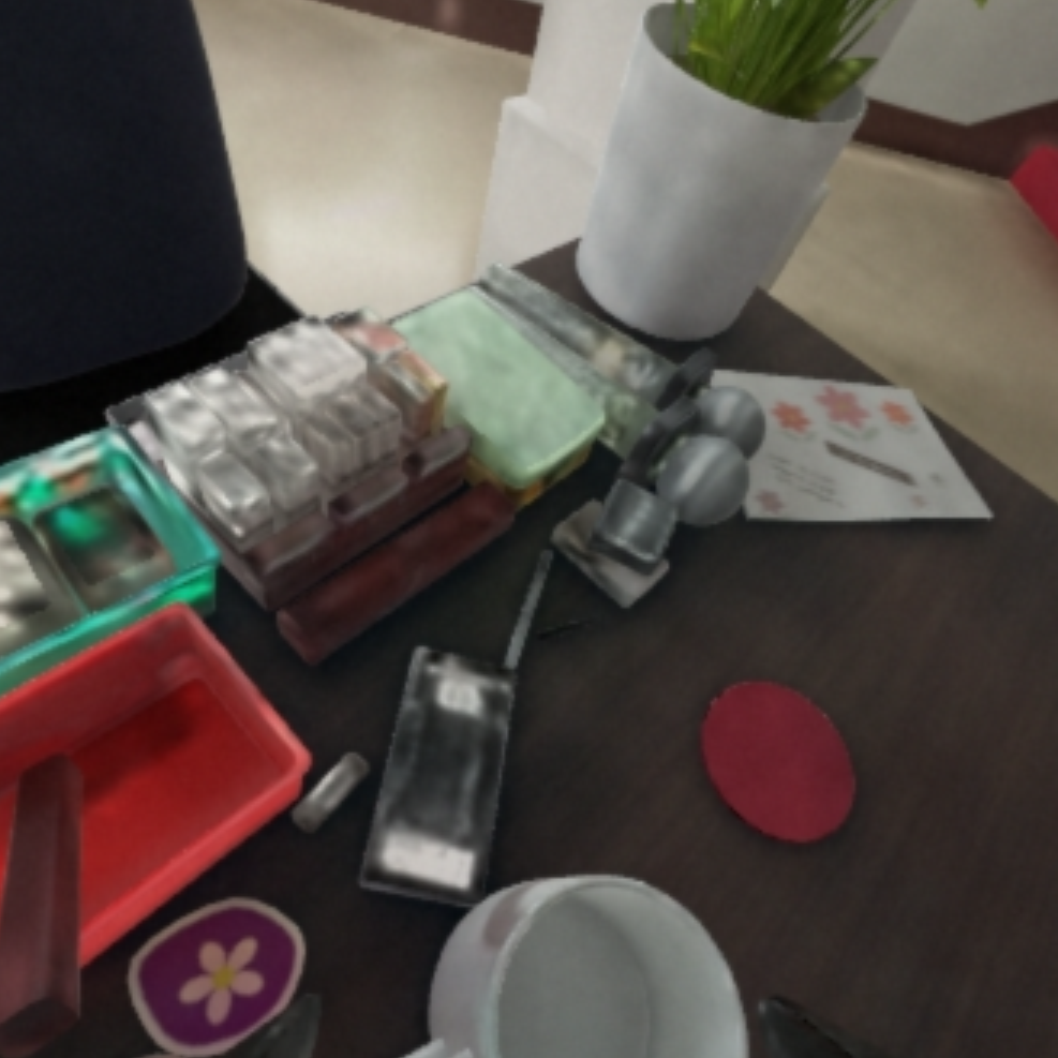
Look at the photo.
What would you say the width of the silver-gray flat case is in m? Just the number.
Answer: 0.053
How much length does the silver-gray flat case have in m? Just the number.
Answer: 0.112
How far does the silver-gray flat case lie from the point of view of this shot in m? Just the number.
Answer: 0.303
